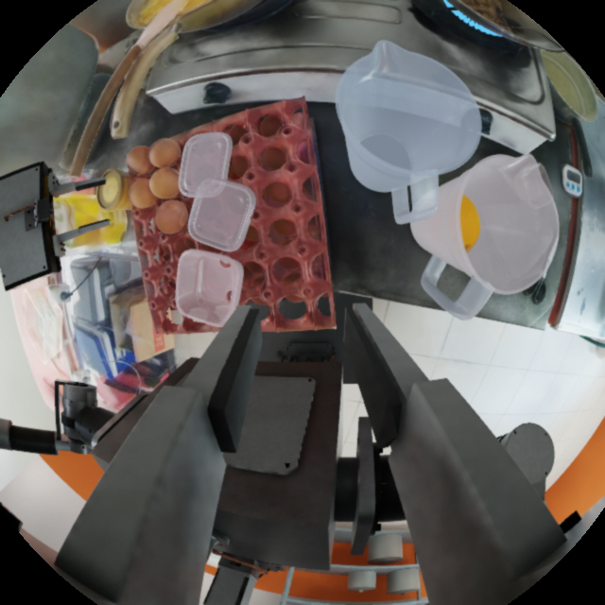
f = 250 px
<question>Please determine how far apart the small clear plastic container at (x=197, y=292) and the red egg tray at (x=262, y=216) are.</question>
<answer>127 mm</answer>
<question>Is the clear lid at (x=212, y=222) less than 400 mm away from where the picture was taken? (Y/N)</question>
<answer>Y</answer>
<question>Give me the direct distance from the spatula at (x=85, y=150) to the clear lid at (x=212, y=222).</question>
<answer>179 mm</answer>
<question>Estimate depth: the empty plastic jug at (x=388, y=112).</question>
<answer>262 mm</answer>
